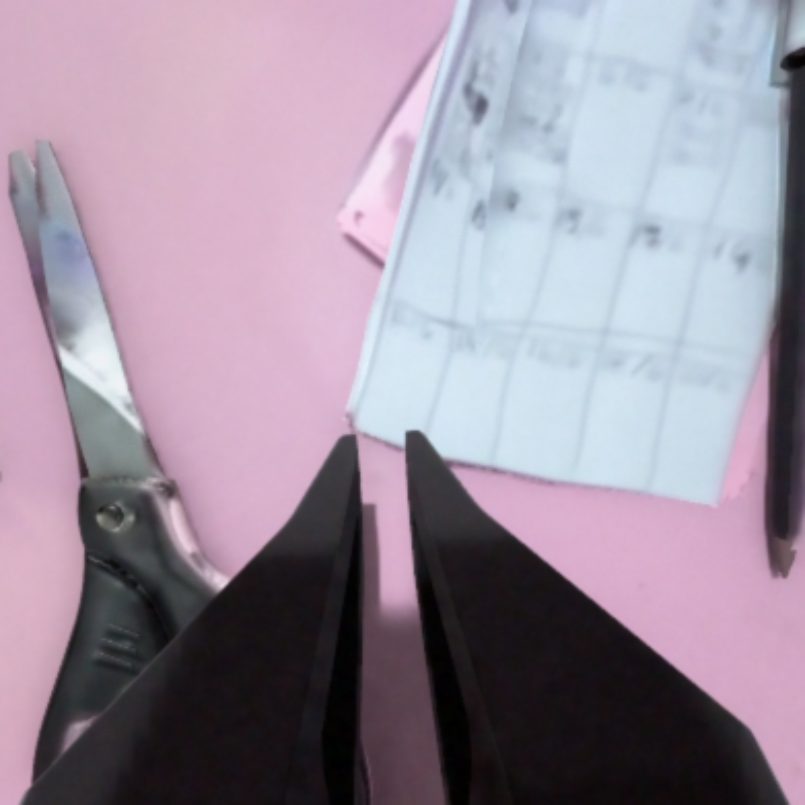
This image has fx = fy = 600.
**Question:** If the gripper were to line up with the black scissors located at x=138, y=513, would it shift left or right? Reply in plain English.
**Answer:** To center on the black scissors, the arm must translate left.

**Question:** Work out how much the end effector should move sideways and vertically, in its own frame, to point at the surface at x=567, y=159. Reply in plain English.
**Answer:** To center the surface at x=567, y=159 on the tool axis, the gripper moves 2.1 in to the right and 1.5 in up.

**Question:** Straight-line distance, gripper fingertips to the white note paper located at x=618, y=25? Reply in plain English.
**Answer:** The gap between the jaw tips and the white note paper located at x=618, y=25 is about 5.1 in.

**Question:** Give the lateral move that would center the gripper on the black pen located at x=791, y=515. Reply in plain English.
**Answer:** To be in line with the black pen located at x=791, y=515, the fingertips should slide 4.4 in to the right.

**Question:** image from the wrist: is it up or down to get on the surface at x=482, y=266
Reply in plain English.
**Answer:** In the wrist camera frame, the gripper points at the surface at x=482, y=266 by going up.

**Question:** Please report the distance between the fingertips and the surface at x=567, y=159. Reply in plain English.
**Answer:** Distance from the claw tips to the surface at x=567, y=159 is estimated at 3.8 in.

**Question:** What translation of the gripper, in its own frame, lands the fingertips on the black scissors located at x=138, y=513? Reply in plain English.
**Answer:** The fingertips will meet the black scissors located at x=138, y=513 after a gripper-frame move of 2.5 in to the left, 1.5 in down and 1.0 in forward.

